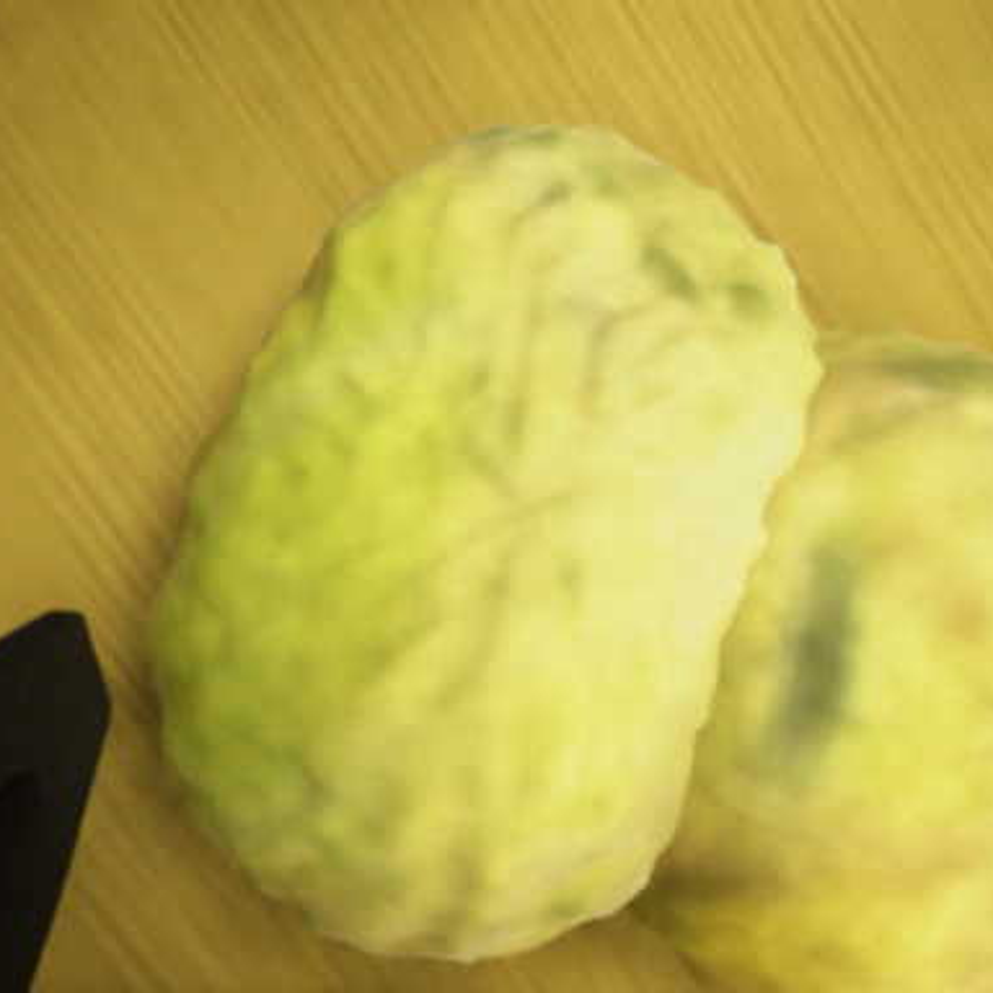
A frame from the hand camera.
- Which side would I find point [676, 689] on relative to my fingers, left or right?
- right
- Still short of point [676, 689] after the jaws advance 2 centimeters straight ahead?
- yes
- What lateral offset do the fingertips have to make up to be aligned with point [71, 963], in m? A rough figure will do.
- left 0.11 meters
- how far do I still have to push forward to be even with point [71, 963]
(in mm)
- 48 millimeters
